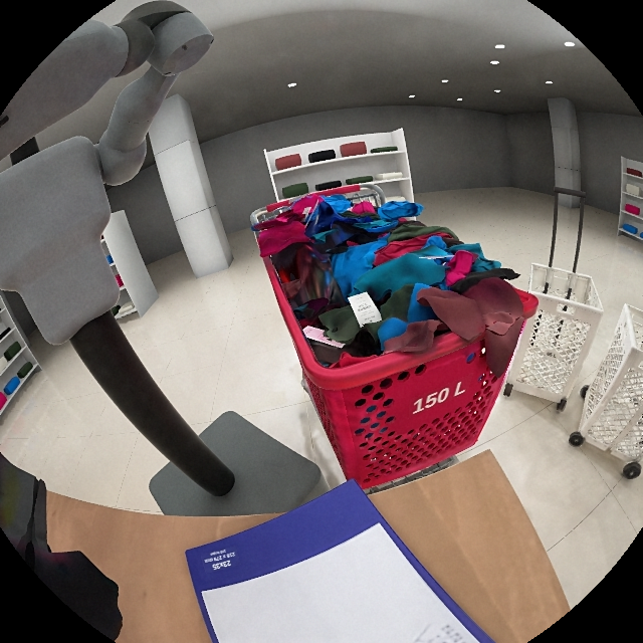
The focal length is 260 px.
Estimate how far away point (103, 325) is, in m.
0.429
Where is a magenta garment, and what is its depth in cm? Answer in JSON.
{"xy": [278, 235], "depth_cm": 67.6}
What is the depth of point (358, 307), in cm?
52.3
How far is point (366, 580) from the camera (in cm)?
16.0
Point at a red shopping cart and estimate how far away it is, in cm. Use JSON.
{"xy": [452, 390], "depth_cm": 40.9}
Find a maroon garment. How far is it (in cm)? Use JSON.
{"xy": [463, 317], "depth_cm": 36.0}
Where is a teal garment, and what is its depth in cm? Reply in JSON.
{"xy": [380, 277], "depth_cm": 54.2}
